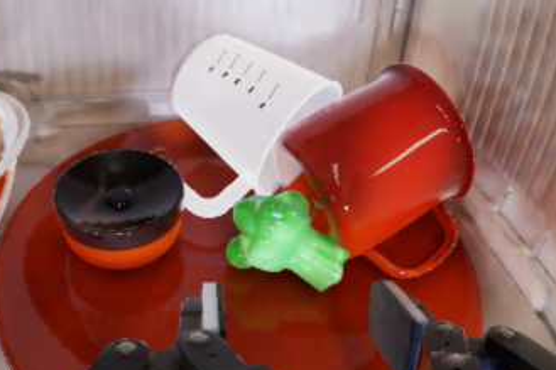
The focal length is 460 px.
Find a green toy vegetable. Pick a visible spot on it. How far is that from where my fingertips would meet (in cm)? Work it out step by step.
Where the fingertips would meet: pixel (293, 304), depth ≈ 16.8 cm
Green toy vegetable: pixel (281, 218), depth ≈ 20.9 cm
Forward = object depth - fingertip depth = 20.9 - 16.8 = 4.1 cm
Right of the fingertips ≈ 0.0 cm
Down from the fingertips ≈ -3.1 cm
Distance = sqrt(forward^2 + right^2 + down^2) = sqrt(4.1^2 + 0.0^2 + (-3.1)^2) = 5.1 cm
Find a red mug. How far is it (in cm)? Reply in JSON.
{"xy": [404, 174], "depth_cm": 20.6}
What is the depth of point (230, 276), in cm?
23.6
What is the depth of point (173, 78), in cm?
31.9
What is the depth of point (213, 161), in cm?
31.6
